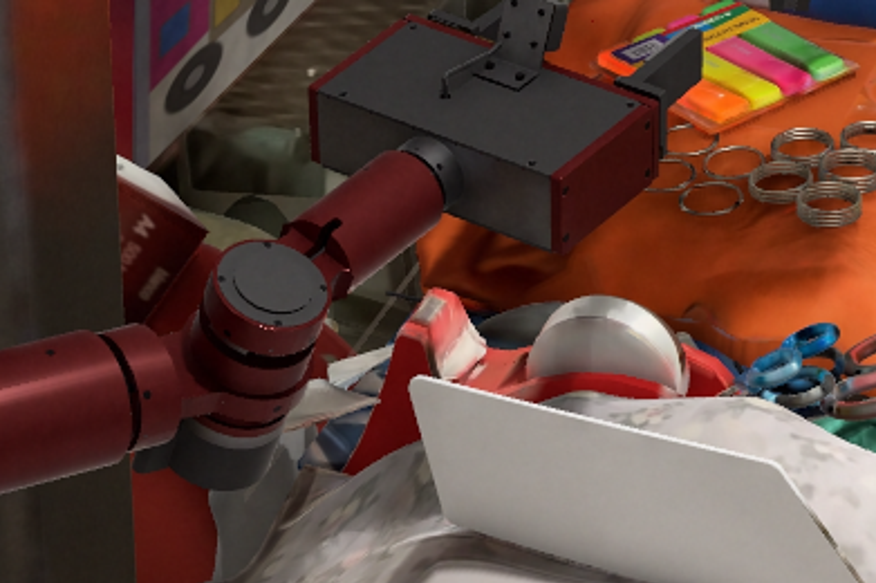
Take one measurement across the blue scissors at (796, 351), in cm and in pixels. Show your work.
Actual size ≈ 5.9 cm
Endpoints: (744, 389), (835, 324)
Apparent size = √((835 − 744)² + (389 − 324)²) = 112 px
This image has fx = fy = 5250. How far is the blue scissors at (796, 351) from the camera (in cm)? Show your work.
Depth = focal length × actual size / apparent size = 5250 × 5.9 / 112 = 276.6 cm
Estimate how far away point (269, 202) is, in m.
4.306
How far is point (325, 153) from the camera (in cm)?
255.1
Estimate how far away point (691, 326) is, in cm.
286.8
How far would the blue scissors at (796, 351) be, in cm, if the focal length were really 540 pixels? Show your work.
Depth = focal length × actual size / apparent size = 540 × 5.9 / 112 = 28.4 cm
